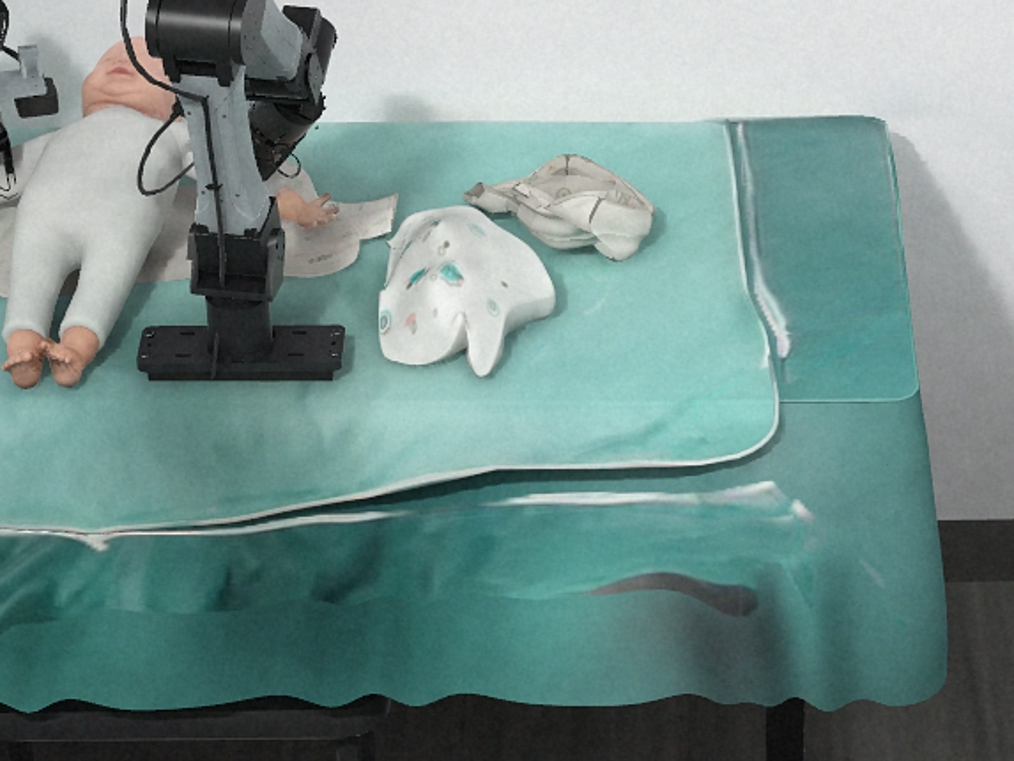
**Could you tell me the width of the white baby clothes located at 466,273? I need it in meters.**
approx. 0.17 meters

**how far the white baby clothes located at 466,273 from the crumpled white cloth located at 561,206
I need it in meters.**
approx. 0.19 meters

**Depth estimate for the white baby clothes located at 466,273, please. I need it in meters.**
approx. 3.35 meters

